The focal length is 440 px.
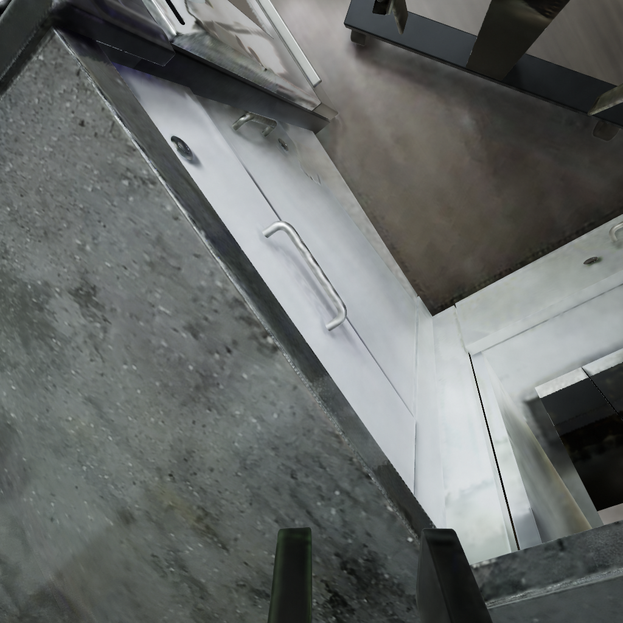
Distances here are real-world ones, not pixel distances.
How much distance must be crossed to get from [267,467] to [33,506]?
0.770 feet

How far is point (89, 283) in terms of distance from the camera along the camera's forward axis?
0.966ft

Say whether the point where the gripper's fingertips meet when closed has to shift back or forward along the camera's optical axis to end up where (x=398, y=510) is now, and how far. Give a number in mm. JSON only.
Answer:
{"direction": "forward", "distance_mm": 197}

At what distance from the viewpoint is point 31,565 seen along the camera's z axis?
41.0 cm

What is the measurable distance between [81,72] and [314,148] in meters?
0.65

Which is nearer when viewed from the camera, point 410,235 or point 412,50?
point 412,50

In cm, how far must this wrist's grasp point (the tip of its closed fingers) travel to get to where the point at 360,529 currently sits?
23.0

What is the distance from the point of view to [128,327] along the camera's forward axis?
0.30m

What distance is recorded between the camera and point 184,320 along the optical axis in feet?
0.94

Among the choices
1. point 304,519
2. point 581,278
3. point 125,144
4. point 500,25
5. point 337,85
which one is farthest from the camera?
point 337,85

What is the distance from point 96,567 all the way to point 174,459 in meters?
0.16

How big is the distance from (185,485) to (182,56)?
367mm

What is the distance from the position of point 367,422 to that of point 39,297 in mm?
276

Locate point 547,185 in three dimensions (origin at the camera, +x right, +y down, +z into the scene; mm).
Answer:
(527, -282, 971)

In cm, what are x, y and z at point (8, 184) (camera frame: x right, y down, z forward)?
(-19.8, -8.3, 28.5)

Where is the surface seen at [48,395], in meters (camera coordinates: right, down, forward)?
(-0.203, 0.065, 0.336)

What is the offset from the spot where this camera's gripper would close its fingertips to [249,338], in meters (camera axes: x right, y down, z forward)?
(-0.052, -0.038, 0.181)

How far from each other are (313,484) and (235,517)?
7.4cm

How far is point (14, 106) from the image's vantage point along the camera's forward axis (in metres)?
0.27

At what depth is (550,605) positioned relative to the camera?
0.943 feet

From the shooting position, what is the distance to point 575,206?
0.97 metres

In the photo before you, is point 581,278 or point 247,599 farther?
point 581,278

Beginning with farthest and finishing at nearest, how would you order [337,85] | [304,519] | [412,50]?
1. [337,85]
2. [412,50]
3. [304,519]

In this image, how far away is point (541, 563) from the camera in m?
0.30

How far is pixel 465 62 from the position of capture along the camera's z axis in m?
0.85

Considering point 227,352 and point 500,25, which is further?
point 500,25

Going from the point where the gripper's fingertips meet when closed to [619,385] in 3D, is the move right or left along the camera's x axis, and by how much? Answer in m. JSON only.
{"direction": "right", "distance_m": 0.419}
